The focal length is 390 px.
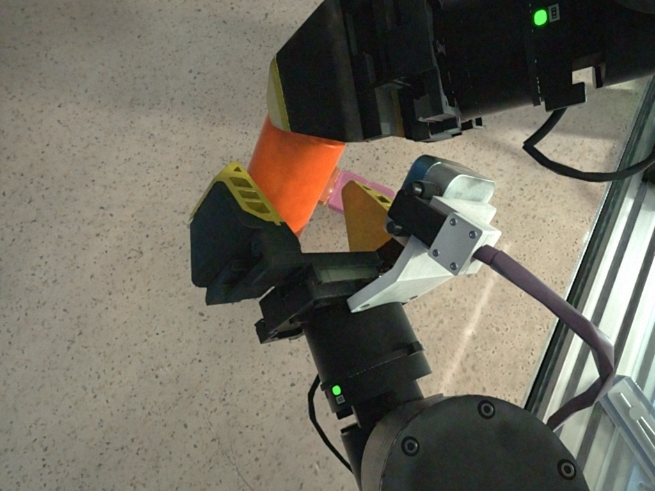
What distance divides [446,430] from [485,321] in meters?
0.292

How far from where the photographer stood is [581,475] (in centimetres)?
10.4

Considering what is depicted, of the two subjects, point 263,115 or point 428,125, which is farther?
point 263,115

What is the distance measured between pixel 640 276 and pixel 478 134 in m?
0.226

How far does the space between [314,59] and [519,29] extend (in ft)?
0.274

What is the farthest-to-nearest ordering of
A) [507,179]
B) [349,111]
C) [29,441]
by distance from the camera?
[507,179] > [29,441] > [349,111]

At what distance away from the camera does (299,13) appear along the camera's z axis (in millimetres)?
437

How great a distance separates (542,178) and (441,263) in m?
0.335

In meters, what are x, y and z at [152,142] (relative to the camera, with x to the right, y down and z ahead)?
(-0.176, -0.104, 0.389)

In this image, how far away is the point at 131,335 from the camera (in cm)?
34.6

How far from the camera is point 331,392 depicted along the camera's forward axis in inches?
7.54

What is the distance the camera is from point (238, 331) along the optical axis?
1.160 feet

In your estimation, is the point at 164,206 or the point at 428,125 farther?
the point at 164,206

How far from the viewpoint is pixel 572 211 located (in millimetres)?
407

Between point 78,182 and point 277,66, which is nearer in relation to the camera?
point 277,66

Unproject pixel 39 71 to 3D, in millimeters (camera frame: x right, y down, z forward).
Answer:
(-296, -179, 396)

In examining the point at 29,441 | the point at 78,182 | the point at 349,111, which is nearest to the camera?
the point at 349,111

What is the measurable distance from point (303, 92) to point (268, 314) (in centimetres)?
10.7

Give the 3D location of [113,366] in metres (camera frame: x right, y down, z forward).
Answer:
(-0.188, 0.106, 0.339)

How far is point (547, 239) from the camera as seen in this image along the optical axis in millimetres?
398

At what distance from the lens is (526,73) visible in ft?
0.521

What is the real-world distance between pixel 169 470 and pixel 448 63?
0.361m

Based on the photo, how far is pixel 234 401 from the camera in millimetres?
340
